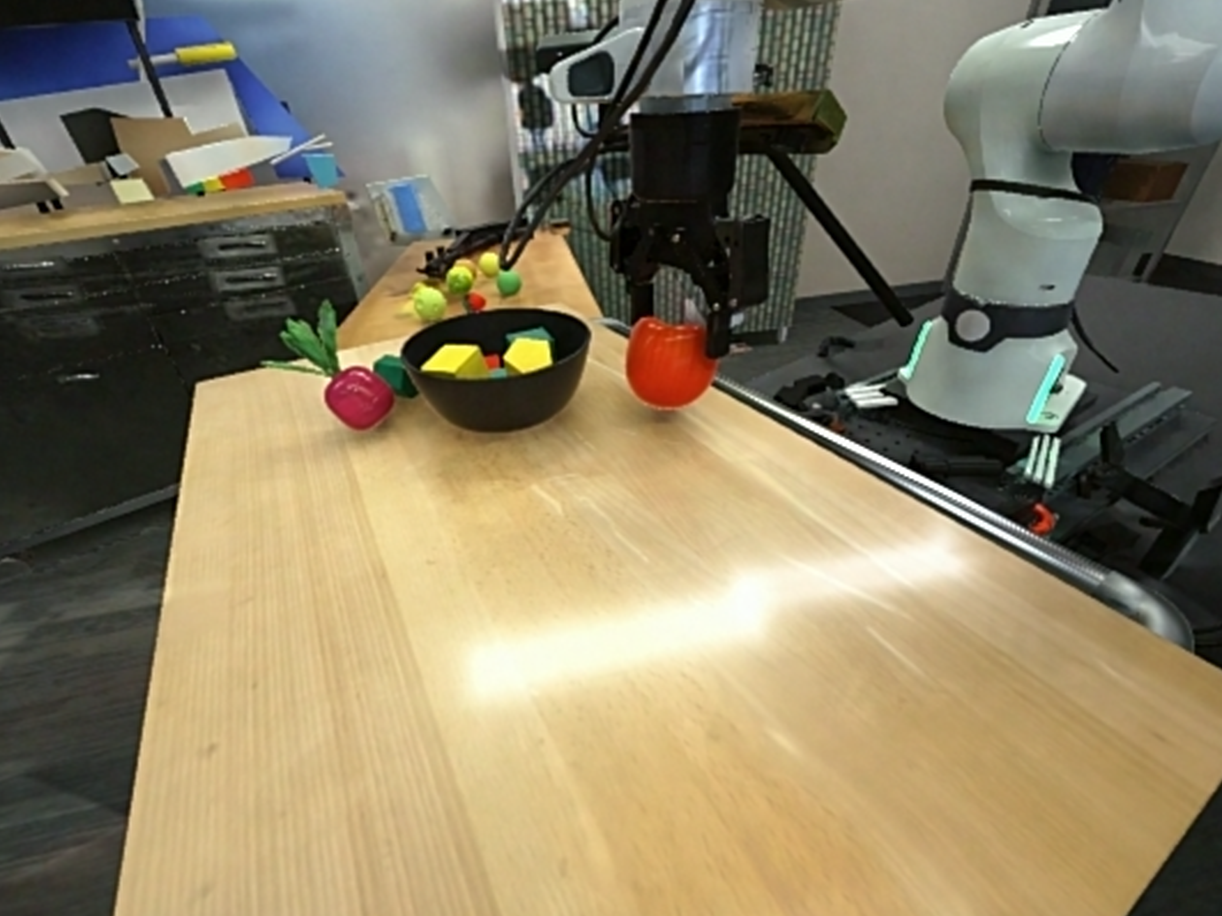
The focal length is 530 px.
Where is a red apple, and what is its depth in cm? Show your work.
Position in the image: (659, 355)
Edge pixels: (626, 358), (715, 372)
Apparent size = sqrt((715 - 626)^2 + (372 - 358)^2) = 90 px
True size ≈ 7.3 cm
Depth = focal length * true size / apparent size = 530 * 7.3 / 90 = 43.0 cm
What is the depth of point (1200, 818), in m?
0.940
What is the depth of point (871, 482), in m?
0.381
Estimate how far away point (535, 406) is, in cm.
43.9
